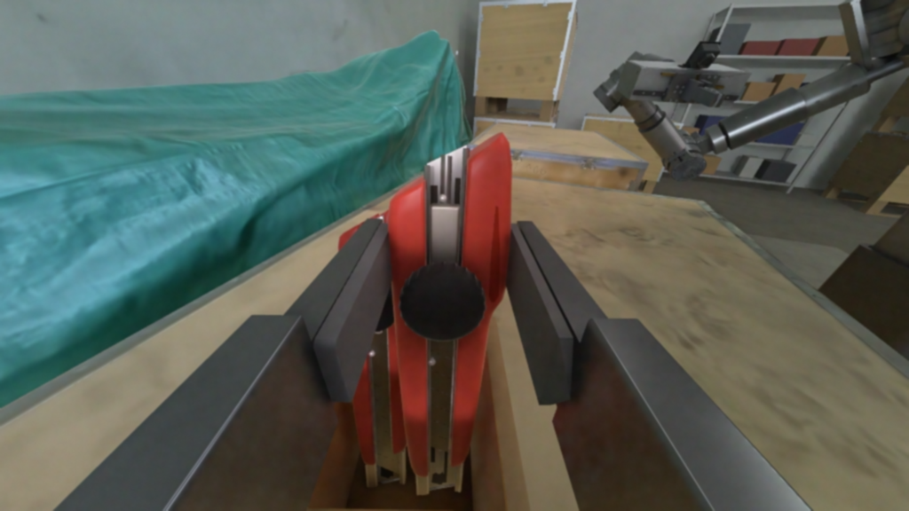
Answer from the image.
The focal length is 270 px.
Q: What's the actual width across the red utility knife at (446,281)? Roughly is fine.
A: Roughly 3 centimeters.
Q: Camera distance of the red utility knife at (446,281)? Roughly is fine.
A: Roughly 6 centimeters.
